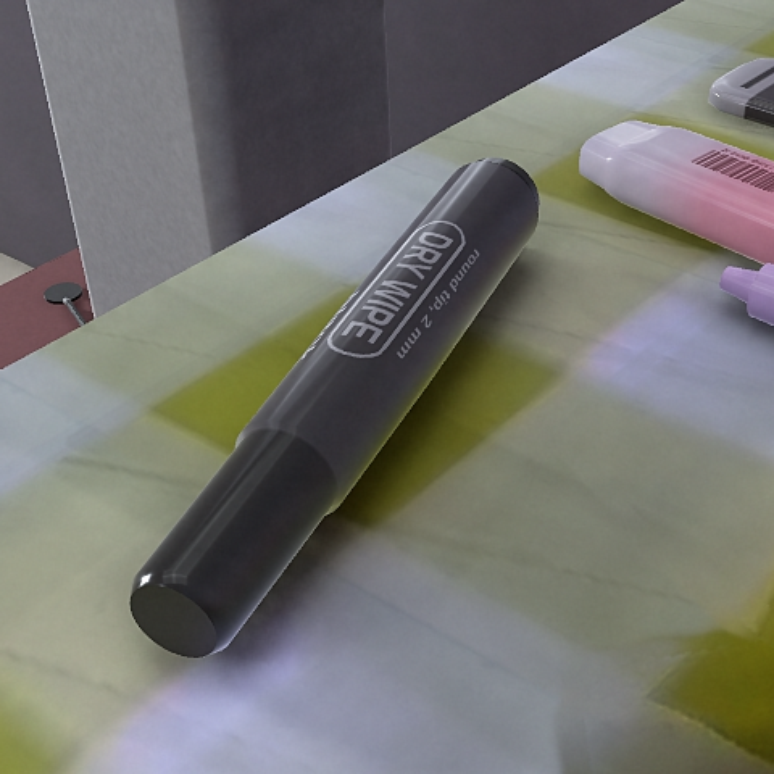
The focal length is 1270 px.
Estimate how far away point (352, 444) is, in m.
0.19
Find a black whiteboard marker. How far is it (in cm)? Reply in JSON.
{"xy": [274, 495], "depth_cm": 17.8}
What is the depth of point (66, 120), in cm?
68.8
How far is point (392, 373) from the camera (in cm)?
20.3
